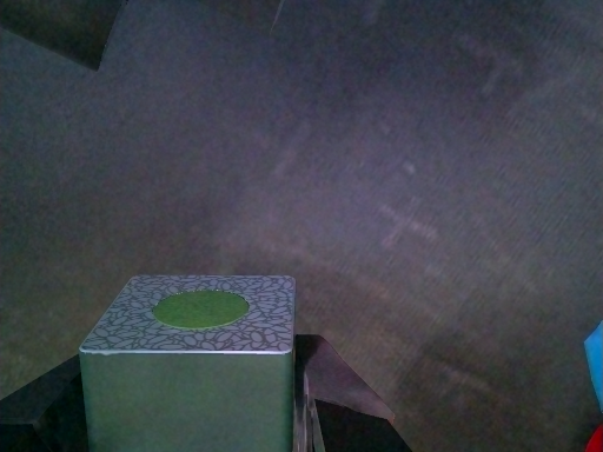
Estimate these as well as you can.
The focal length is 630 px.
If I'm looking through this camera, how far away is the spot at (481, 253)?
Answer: 0.189 m.
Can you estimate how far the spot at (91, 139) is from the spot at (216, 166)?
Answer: 0.036 m.
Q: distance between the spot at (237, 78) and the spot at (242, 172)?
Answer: 0.026 m.
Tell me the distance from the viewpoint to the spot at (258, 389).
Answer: 0.108 m.
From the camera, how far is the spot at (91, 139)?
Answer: 0.177 m.
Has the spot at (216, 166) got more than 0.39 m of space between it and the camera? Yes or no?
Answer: No.
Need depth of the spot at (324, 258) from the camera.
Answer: 0.188 m.
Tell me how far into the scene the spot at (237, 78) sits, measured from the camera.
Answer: 0.172 m.
